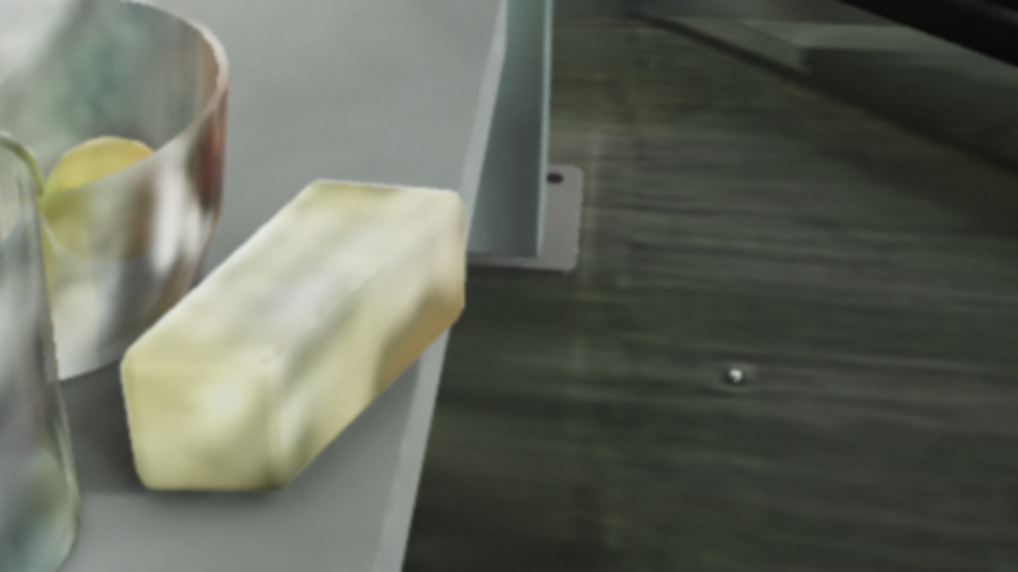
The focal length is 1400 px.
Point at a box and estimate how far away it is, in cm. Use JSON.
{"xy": [320, 258], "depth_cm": 37.1}
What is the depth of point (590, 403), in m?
0.609
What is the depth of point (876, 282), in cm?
67.3
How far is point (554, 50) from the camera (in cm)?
88.9
